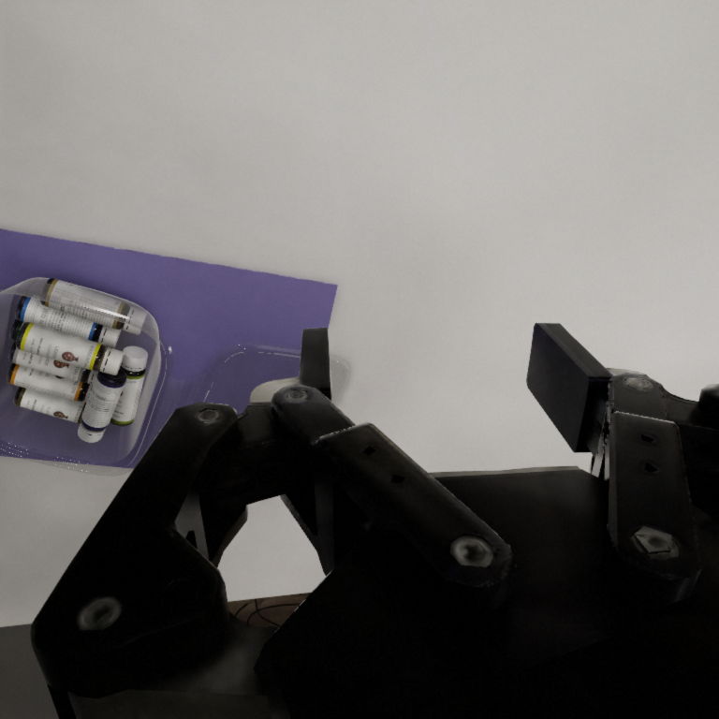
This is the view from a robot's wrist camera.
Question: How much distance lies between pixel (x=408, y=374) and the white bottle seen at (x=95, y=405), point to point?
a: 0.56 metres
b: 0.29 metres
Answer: b

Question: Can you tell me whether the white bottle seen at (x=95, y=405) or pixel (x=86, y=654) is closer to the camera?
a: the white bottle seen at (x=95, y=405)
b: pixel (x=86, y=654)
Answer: b

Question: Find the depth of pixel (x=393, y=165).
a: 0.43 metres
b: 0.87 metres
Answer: a

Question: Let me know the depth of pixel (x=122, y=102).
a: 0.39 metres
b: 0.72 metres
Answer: a

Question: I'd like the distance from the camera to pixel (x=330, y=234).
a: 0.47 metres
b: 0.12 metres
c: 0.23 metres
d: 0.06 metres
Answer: a

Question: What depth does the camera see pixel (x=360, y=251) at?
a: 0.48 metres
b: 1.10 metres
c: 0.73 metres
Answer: a

